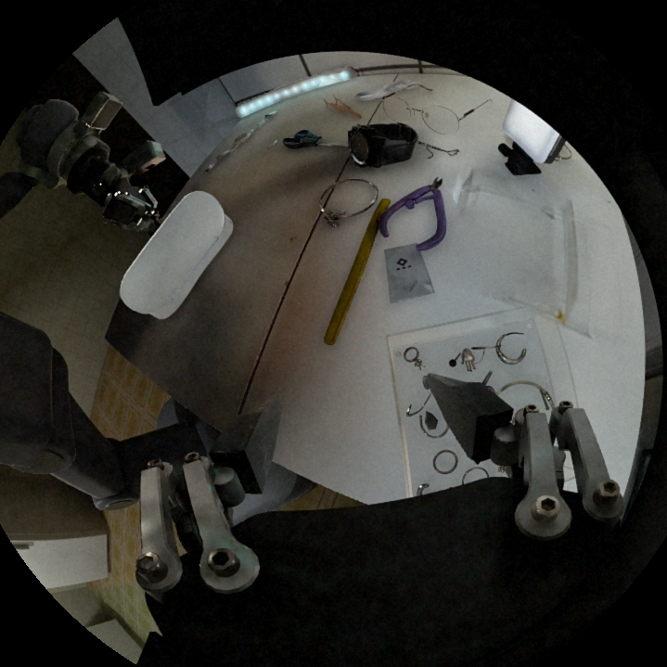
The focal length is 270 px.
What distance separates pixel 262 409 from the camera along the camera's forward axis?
0.345ft

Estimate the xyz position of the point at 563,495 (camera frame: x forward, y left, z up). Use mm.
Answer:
(33, -47, -34)

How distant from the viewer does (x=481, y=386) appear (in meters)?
0.095

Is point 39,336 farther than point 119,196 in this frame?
Yes

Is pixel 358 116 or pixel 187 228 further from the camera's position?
pixel 358 116

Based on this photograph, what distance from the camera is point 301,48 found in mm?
9

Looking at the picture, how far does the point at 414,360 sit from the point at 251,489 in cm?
14.1

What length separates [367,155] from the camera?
24.9 centimetres

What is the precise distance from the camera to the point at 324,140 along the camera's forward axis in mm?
315

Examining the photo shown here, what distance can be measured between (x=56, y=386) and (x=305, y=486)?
70.0 cm

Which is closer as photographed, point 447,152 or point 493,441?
point 493,441

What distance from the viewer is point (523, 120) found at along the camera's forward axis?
154 mm

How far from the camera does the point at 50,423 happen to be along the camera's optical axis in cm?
20.3

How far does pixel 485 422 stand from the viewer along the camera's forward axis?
0.075m

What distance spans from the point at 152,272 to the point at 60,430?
29.9 centimetres

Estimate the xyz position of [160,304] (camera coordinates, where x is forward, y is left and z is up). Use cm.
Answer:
(25.6, 19.5, 3.3)

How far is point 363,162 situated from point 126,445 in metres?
0.873
